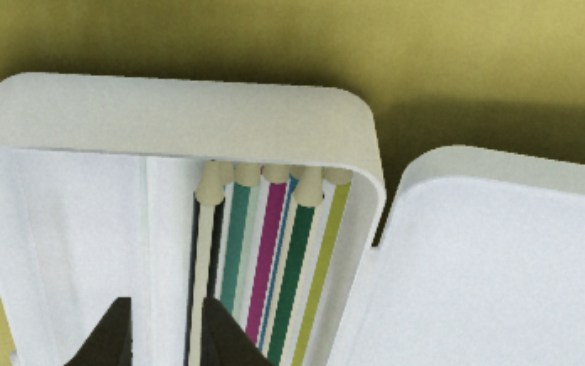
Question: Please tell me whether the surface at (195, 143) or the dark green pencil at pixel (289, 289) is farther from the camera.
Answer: Looks like the dark green pencil at pixel (289, 289).

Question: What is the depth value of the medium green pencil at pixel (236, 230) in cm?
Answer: I'd say 20.7 cm.

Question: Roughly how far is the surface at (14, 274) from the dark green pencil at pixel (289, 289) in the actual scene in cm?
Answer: roughly 7.2 cm

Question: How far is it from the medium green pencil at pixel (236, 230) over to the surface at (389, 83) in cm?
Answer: Roughly 5.3 cm.

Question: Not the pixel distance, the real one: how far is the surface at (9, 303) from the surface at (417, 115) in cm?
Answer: About 11.1 cm.

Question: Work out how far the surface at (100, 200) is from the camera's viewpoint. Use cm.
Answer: Roughly 20.9 cm from the viewpoint.

